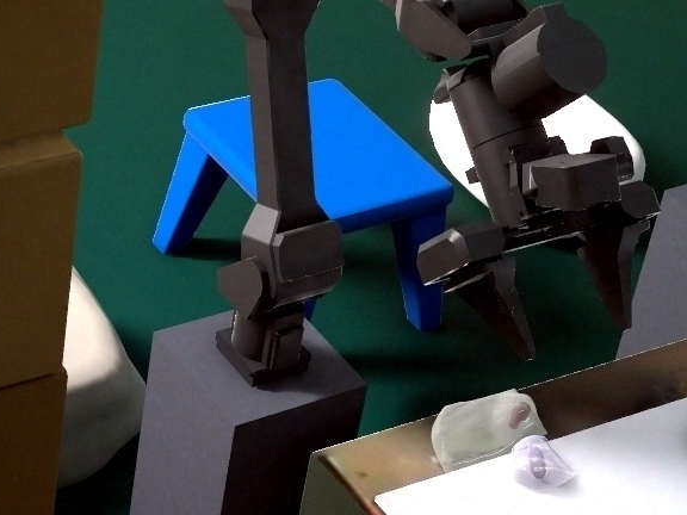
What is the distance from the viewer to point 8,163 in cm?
87.7

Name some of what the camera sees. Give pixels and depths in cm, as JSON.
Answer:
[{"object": "small clear bag", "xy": [545, 471], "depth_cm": 180.3}]

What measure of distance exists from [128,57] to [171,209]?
454mm

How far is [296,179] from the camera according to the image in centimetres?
178.0

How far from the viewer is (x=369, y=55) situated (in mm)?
3050

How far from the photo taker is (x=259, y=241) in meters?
1.786

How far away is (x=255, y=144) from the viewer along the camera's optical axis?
178.3 cm

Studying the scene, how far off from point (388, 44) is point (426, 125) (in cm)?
21.4

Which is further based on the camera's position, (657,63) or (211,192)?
(657,63)

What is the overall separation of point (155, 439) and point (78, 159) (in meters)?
1.081

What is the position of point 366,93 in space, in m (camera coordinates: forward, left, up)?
(2.963, -0.032, 0.229)

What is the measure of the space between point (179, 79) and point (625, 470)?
1.244m

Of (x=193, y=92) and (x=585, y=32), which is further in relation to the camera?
(x=193, y=92)

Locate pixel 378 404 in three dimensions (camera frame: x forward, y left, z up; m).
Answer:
(2.414, -0.040, -0.167)

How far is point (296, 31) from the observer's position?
1.744m

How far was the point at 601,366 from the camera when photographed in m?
1.975

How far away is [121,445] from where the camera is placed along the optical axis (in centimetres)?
223.5

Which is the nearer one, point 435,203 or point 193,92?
point 435,203
